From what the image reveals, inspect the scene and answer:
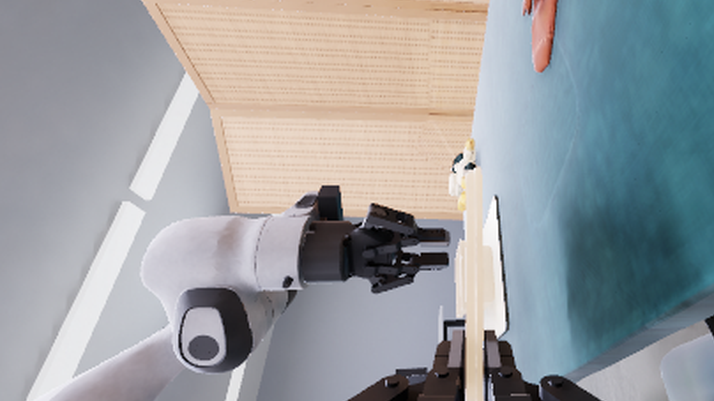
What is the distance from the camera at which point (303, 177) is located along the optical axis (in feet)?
6.036

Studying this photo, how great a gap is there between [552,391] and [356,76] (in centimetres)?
143.3

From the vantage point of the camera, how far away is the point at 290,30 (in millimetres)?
1338

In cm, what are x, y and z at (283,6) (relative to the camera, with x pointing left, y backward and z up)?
(21.8, -125.2, 60.3)

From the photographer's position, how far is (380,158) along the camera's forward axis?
1730 millimetres

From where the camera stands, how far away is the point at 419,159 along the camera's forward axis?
66.99 inches

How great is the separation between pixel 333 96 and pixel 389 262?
1161 millimetres

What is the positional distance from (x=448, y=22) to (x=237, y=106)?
908 millimetres

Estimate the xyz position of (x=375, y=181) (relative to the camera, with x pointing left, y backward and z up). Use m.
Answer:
(-0.094, -1.789, 0.094)

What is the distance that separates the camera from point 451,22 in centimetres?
118.9

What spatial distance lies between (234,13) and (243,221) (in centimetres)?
100.6

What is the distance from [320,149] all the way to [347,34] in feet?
1.850

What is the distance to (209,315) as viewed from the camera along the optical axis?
0.531 m

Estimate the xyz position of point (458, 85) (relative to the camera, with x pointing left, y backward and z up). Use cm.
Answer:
(-38.0, -142.8, 43.6)

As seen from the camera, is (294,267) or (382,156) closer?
(294,267)

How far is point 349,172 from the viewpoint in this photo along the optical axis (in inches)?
70.44

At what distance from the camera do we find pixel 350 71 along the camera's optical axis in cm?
145.3

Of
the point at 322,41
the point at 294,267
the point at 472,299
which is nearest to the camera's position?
the point at 472,299

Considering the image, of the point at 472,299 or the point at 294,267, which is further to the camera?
the point at 294,267

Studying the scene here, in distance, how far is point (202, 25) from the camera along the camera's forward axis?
4.530ft

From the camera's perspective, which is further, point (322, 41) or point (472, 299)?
point (322, 41)

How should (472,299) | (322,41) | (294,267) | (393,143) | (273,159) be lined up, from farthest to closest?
(273,159), (393,143), (322,41), (294,267), (472,299)
